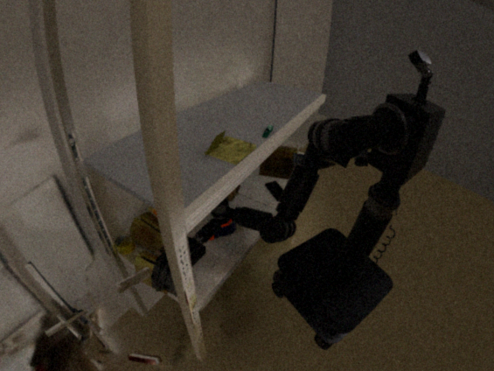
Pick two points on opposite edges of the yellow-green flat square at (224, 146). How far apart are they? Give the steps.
True size ≈ 11.5 cm
Edge pixels: (212, 141), (245, 157)
Size in the image = √((245 − 212)² + (157 − 141)²) = 37 px
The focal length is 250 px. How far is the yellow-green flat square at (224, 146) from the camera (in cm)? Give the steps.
Depth = focal length × true size / size in the image = 250 × 11.5 / 37 = 77.7 cm
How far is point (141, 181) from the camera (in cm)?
66.2
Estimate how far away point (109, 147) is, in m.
0.827
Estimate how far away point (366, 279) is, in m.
1.258
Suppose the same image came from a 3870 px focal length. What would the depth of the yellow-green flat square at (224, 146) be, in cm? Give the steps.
Depth = focal length × true size / size in the image = 3870 × 11.5 / 37 = 1202.8 cm
